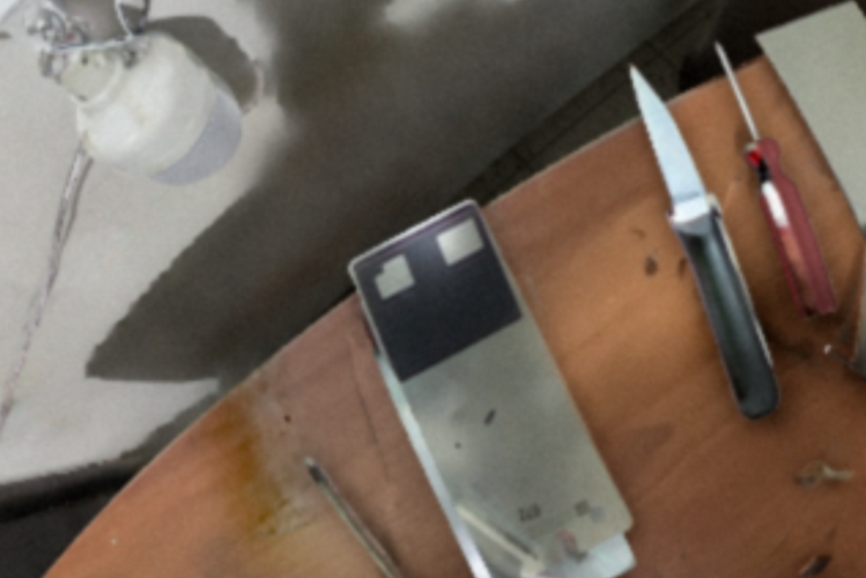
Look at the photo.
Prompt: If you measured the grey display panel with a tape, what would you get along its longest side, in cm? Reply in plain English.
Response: Probably 15.7 cm.

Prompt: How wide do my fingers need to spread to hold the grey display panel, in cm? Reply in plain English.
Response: Looks like 6.3 cm.

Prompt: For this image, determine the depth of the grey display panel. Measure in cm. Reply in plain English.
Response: The depth is 25.9 cm.

